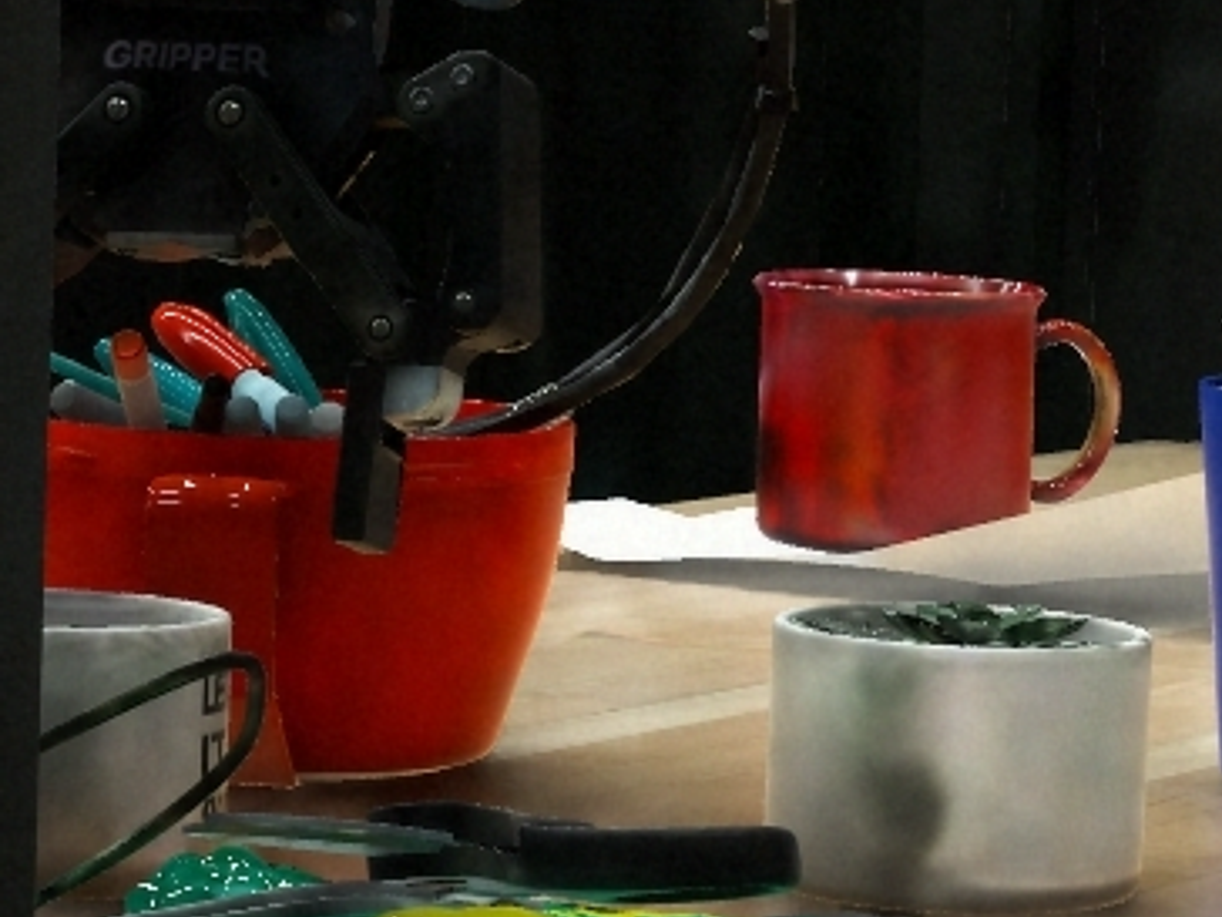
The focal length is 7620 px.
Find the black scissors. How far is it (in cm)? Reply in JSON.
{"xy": [569, 861], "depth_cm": 129.5}
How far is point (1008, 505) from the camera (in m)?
2.283
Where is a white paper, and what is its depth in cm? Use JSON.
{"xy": [1106, 532], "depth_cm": 216.1}
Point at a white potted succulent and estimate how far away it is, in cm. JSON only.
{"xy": [998, 787], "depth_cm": 157.3}
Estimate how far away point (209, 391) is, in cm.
168.9
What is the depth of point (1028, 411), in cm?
229.3
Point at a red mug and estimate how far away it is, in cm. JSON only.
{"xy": [874, 428], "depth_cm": 226.3}
